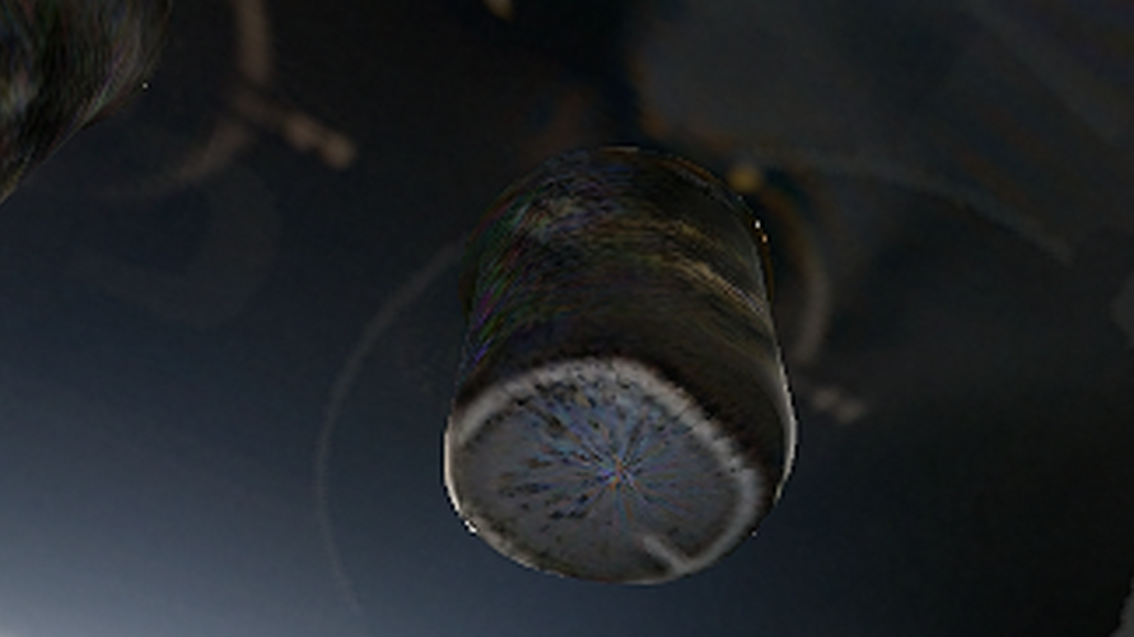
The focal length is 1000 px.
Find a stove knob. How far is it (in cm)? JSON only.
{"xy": [670, 470], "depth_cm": 12.2}
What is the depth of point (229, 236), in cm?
14.9
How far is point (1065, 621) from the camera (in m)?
0.201
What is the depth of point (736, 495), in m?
0.124
